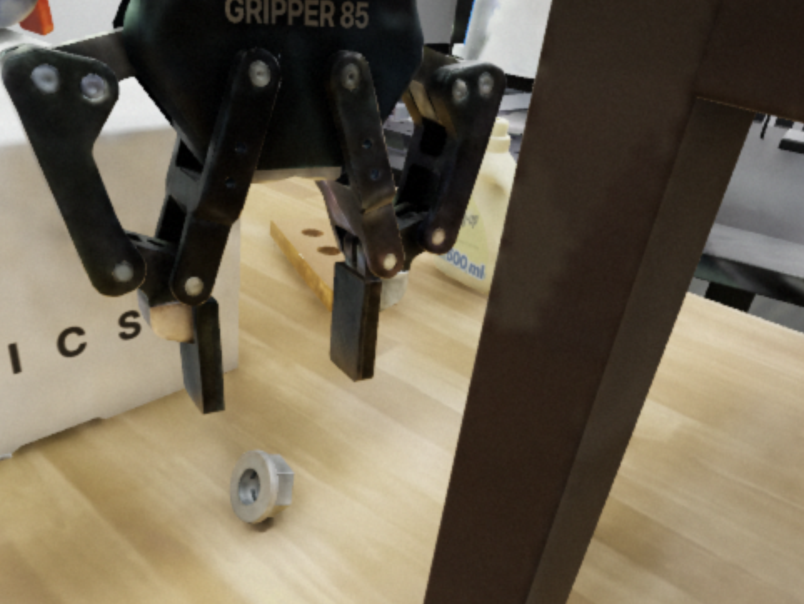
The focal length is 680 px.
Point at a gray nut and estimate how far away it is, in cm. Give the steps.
Pixel: (251, 483)
Edge pixels: (261, 450), (261, 521)
Apparent size = 521 − 450 = 71 px
Physical size ≈ 2.3 cm
Depth = focal length × physical size / apparent size = 680 × 2.3 / 71 = 22.0 cm
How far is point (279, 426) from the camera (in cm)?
27.9
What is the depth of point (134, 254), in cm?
17.3
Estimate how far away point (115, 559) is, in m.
0.21
